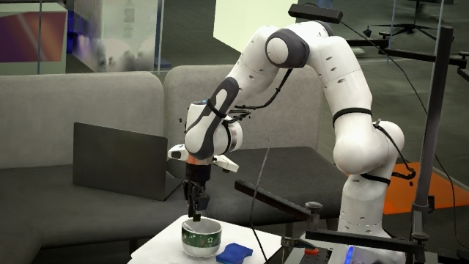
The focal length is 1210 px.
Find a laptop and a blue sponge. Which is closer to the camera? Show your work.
Laptop: at (92, 150), depth ≈ 443.0 cm
Blue sponge: at (234, 254), depth ≈ 355.9 cm
Compare the depths: 355.9 < 443.0
Closer: blue sponge
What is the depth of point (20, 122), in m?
4.587
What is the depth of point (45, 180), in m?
4.530
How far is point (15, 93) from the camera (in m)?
4.556
